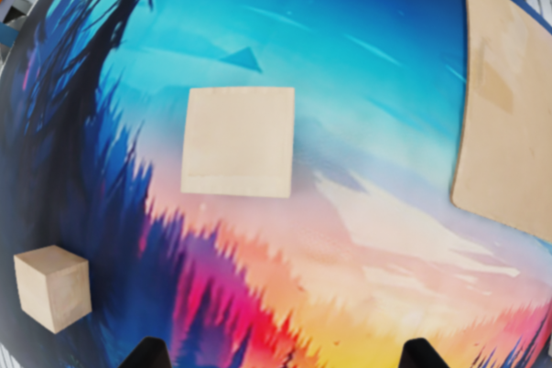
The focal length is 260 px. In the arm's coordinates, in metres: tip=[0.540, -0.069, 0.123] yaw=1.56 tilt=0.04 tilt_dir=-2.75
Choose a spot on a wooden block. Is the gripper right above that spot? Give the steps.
Wooden block: at (244, 155)
Spot straight below the gripper: (289, 270)
Error right in the picture: about -0.022 m
Error up in the picture: about 0.079 m
Picture right, in the arm's axes = (cos(yaw), sin(yaw)) = (cos(1.56), sin(1.56)) = (0.011, 1.000)
Picture up, in the arm's axes = (-sin(yaw), cos(yaw)) = (-1.000, 0.011)
Move = error right * picture right + error up * picture up = -0.022 * (0.011, 1.000) + 0.079 * (-1.000, 0.011) = (-0.079, -0.021) m
Goal = tip + move = (0.540, -0.069) + (-0.079, -0.021) = (0.461, -0.090) m
Distance to move = sqrt((-0.079)^2 + (-0.021)^2) = 0.082 m
Lined up (within 0.02 m)? 0.082 >= 0.02, so no
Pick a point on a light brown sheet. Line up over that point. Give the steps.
Light brown sheet: at (538, 176)
Spot straight below the gripper: (289, 270)
Error right in the picture: about 0.258 m
Error up in the picture: about 0.077 m
Picture right, in the arm's axes = (cos(yaw), sin(yaw)) = (cos(1.56), sin(1.56)) = (0.011, 1.000)
Picture up, in the arm's axes = (-sin(yaw), cos(yaw)) = (-1.000, 0.011)
Move = error right * picture right + error up * picture up = 0.258 * (0.011, 1.000) + 0.077 * (-1.000, 0.011) = (-0.074, 0.259) m
Goal = tip + move = (0.540, -0.069) + (-0.074, 0.259) = (0.466, 0.190) m
Distance to move = sqrt((-0.074)^2 + 0.259^2) = 0.269 m
Lined up already (within 0.02 m)? 0.269 >= 0.02, so no
